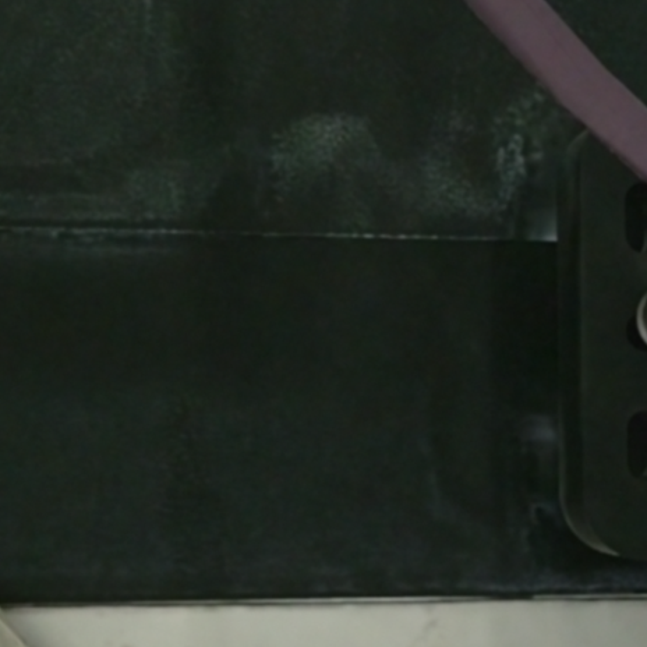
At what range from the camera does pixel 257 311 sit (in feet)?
0.645

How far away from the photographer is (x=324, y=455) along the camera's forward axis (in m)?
0.196

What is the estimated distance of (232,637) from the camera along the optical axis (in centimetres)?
19.3

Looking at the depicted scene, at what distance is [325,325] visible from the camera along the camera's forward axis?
19.8cm

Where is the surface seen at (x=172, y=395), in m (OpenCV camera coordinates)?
(-0.026, 0.012, 0.193)

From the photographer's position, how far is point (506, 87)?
206mm

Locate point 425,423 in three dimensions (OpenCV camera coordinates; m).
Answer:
(0.018, 0.017, 0.199)

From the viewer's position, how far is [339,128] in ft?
0.659

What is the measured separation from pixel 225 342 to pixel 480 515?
2.10 inches

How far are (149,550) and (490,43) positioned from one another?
4.16 inches

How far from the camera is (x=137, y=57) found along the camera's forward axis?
0.646 feet

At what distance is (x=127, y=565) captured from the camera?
0.622 ft

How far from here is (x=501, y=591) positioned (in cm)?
19.8

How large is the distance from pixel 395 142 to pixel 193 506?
7.2 centimetres

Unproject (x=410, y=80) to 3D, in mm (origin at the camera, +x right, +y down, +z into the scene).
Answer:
(15, -42, 204)
